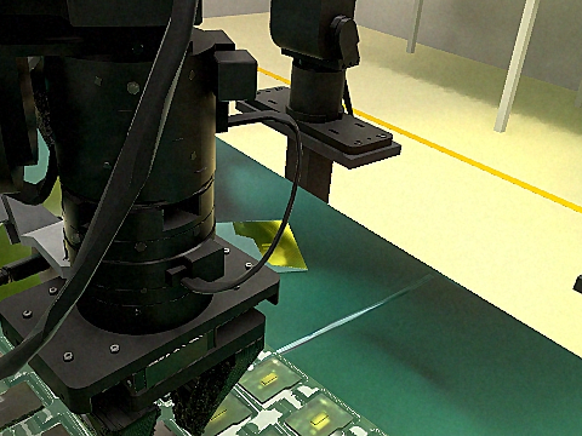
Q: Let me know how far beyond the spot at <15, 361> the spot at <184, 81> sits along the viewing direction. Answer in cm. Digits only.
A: 5.1
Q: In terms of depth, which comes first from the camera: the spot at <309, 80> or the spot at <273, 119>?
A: spot at <273, 119>
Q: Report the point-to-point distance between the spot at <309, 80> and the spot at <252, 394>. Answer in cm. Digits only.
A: 41.8
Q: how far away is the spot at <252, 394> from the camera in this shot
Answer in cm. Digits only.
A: 34.6
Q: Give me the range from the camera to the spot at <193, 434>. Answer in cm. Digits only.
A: 31.0
